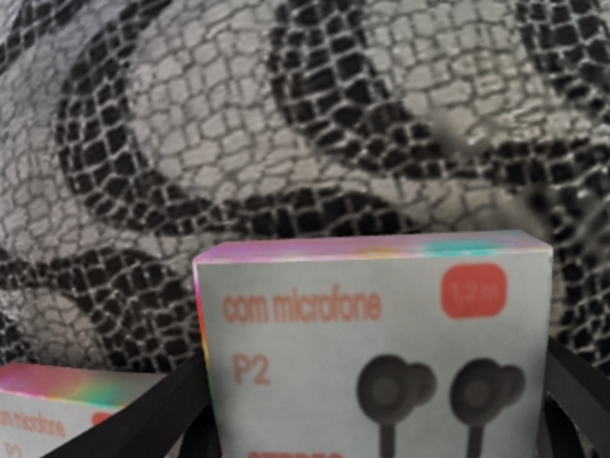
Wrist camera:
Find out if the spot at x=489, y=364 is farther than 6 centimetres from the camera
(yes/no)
yes
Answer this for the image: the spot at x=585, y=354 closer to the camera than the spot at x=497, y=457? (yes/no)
no
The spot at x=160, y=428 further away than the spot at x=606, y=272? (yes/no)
no
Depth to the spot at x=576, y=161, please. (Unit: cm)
11.8
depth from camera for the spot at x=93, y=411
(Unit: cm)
12.0
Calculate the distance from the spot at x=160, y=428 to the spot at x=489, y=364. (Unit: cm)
6.8
